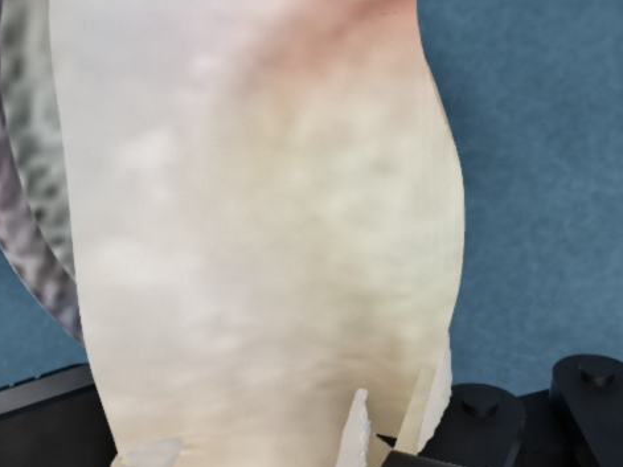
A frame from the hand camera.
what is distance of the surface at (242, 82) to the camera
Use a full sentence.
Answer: The surface at (242, 82) is at a depth of 139 mm.
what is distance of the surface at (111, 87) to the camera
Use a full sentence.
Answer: The surface at (111, 87) is at a depth of 137 mm.
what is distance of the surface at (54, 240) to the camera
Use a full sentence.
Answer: The surface at (54, 240) is at a depth of 158 mm.
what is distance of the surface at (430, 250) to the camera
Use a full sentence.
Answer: The surface at (430, 250) is at a depth of 149 mm.
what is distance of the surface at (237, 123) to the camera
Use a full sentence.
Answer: The surface at (237, 123) is at a depth of 142 mm.
